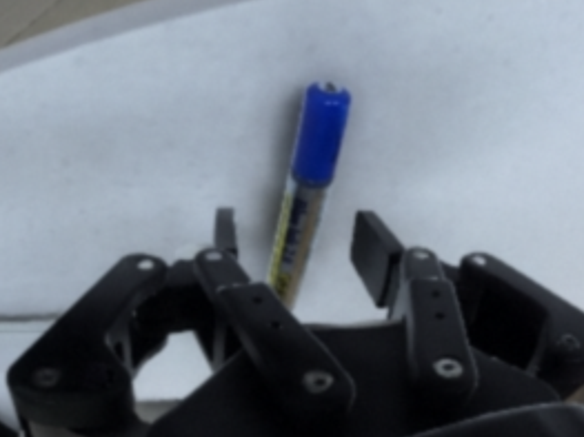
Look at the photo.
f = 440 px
How far off is pixel <574, 63> from whoever took this picture? (in cm) Return JSON.
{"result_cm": 16.6}
What is the distance between the camera and pixel <118, 214>? (in cm) Return JSON.
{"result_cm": 19.3}
If I'm looking through this camera, how far away is the marker near <296, 209>? (in cm) Return JSON.
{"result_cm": 17.9}
Figure out whether pixel <358, 340> or pixel <227, 200> is nearer the camera. Return JSON.
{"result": "pixel <358, 340>"}
Which would the camera see as farther away: pixel <376, 362> or pixel <296, 211>? Return JSON.
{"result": "pixel <296, 211>"}
